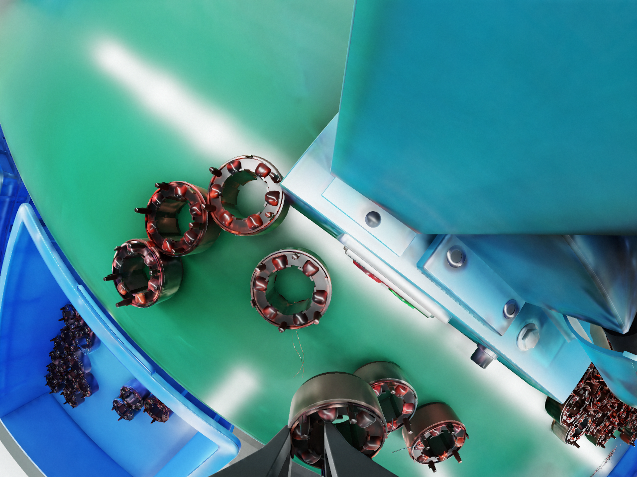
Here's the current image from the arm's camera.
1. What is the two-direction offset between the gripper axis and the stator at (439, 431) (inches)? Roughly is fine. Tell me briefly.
The gripper should go 4 inches right and 2 inches down.
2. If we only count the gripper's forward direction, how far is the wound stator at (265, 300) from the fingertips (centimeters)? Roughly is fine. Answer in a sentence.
Only counting the approach direction, the wound stator at (265, 300) is forward of the fingertip plane by 5 centimeters.
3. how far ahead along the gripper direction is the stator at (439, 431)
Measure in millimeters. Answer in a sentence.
Moving straight along its axis, the tool tip reaches the level of the stator at (439, 431) after 40 millimeters.
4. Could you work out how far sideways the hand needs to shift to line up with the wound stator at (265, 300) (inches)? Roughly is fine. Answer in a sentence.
The off-center distance of the wound stator at (265, 300) from the gripper centerline is 1 inch left.
